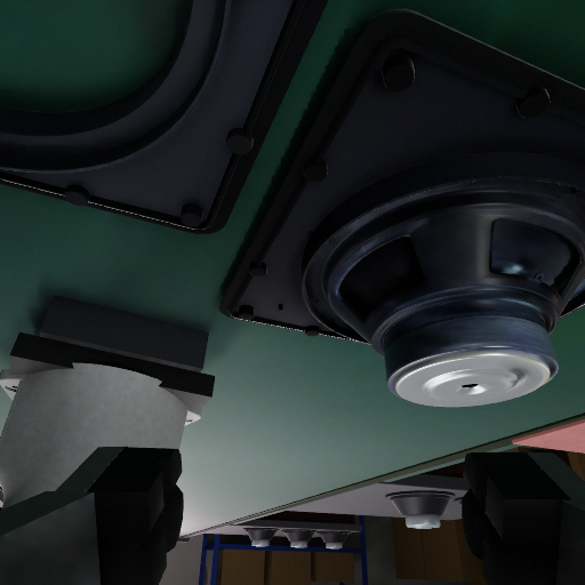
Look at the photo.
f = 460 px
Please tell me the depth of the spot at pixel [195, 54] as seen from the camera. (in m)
0.188 meters.
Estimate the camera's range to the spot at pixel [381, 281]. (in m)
I'd estimate 0.289 meters.
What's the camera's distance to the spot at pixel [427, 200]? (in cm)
Somewhere near 25.3 centimeters.
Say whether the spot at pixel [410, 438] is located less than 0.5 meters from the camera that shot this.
No
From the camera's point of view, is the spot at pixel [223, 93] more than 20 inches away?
No
